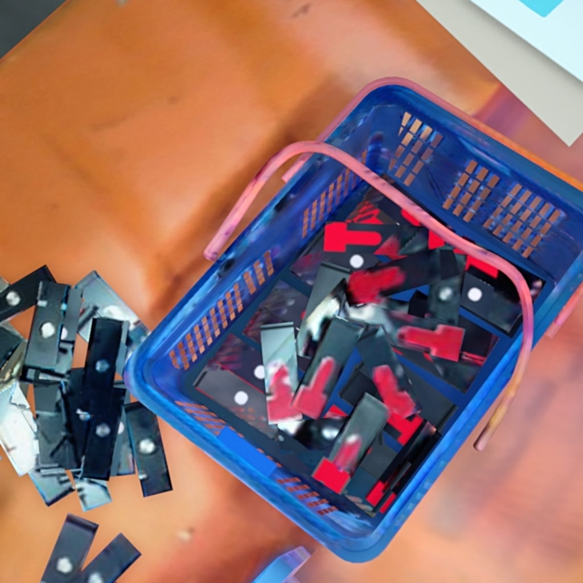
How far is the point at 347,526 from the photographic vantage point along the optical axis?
2.481 feet

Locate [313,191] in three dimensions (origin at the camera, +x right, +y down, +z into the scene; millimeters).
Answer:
(13, -61, 787)

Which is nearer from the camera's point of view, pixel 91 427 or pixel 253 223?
pixel 253 223

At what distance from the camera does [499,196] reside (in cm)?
78.8

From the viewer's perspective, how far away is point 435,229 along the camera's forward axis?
0.736 metres

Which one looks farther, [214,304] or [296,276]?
[296,276]

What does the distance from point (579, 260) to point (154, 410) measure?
259 millimetres

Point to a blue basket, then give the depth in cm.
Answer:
(382, 120), 79.3 cm

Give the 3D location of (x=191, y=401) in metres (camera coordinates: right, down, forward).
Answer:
(-0.063, 0.069, 0.814)

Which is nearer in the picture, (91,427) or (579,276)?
(579,276)

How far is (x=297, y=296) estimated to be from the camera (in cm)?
82.5

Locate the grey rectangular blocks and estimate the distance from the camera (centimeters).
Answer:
(336, 345), 80.9 centimeters

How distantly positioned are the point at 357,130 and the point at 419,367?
0.533ft

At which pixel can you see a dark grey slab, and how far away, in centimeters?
(73, 546), 82.6 centimeters

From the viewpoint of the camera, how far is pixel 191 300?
29.68 inches

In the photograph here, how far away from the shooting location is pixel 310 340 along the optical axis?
815 millimetres

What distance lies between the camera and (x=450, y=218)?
849 millimetres

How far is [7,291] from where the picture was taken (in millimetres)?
862

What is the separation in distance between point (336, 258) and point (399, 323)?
0.196 feet

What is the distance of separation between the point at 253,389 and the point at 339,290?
0.083 meters
